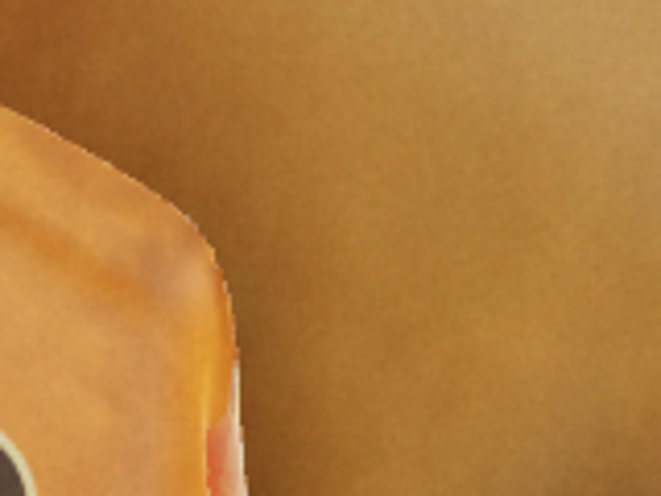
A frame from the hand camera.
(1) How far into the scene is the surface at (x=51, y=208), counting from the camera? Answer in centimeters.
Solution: 12.5 cm
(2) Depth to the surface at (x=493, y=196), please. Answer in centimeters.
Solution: 14.0 cm
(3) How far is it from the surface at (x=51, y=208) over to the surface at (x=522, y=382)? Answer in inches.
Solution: 1.5 in
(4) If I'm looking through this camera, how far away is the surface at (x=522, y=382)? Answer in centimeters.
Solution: 13.9 cm
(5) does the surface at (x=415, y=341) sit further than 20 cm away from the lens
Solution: no
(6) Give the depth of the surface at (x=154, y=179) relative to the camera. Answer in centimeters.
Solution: 16.1 cm
